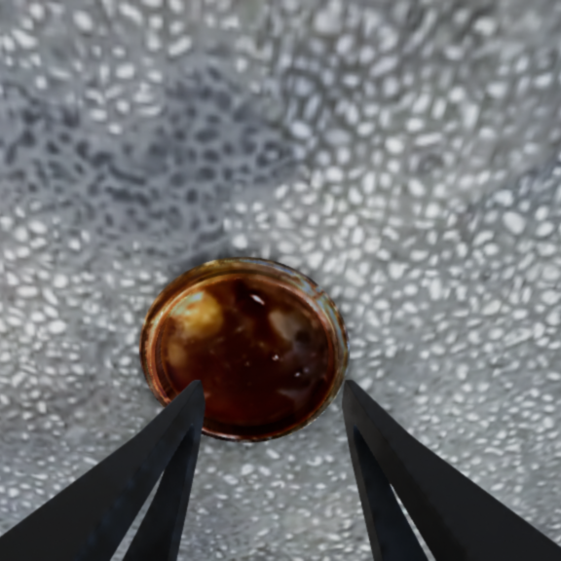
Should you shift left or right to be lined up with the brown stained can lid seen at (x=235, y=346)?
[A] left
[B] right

[A] left

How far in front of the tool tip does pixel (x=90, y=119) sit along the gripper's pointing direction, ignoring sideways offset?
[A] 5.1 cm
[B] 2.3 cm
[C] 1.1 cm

[A] 5.1 cm

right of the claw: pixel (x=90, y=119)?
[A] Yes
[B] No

[B] No

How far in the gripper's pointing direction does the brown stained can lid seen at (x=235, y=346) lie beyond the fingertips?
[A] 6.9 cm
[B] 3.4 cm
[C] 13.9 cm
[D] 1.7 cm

[B] 3.4 cm

